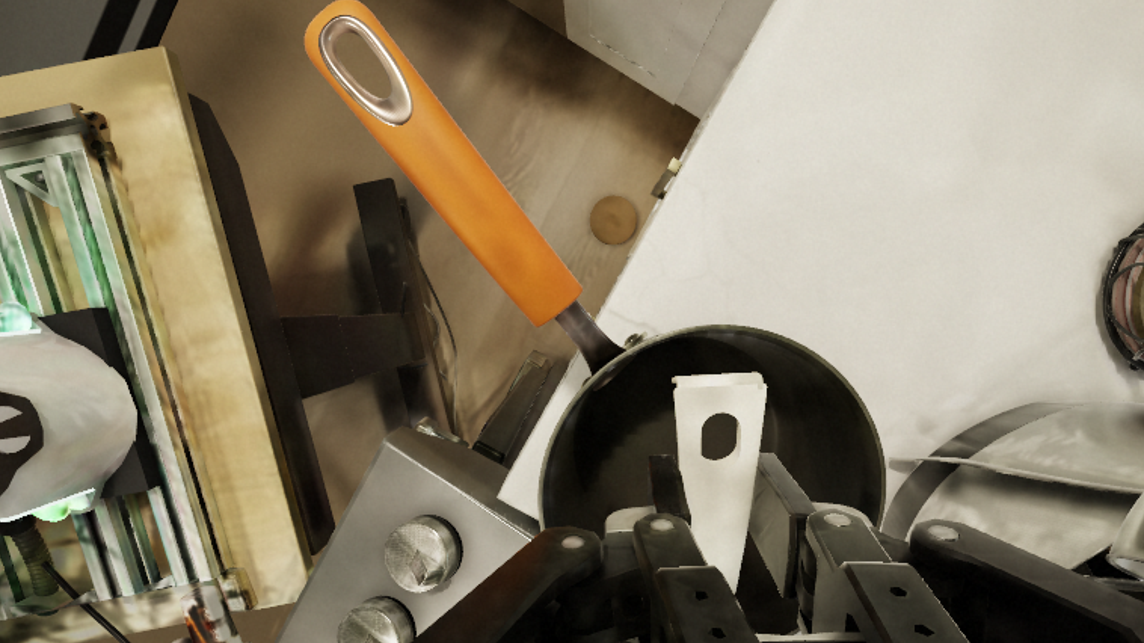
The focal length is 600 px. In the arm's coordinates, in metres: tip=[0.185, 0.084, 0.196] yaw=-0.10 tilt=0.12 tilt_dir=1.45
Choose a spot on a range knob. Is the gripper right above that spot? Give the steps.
Range knob: at (432, 544)
Going straight down, the gripper lands at: (641, 374)
Gap right in the image ≈ -0.140 m
Gap up in the image ≈ -0.109 m
Image right, in the arm's axes = (cos(yaw), sin(yaw)) = (cos(-0.10), sin(-0.10)) = (0.995, -0.100)
Image up, in the arm's axes = (-sin(yaw), cos(yaw)) = (0.100, 0.995)
Move = gap right * image right + gap up * image up = -0.140 * (0.995, -0.100) + (-0.109) * (0.100, 0.995) = (-0.150, -0.094) m
Target = tip + move = (0.185, 0.084) + (-0.150, -0.094) = (0.035, -0.010) m
Distance to move = sqrt((-0.150)^2 + (-0.094)^2) = 0.177 m
Lined up (within 0.02 m)? 0.177 >= 0.02, so no
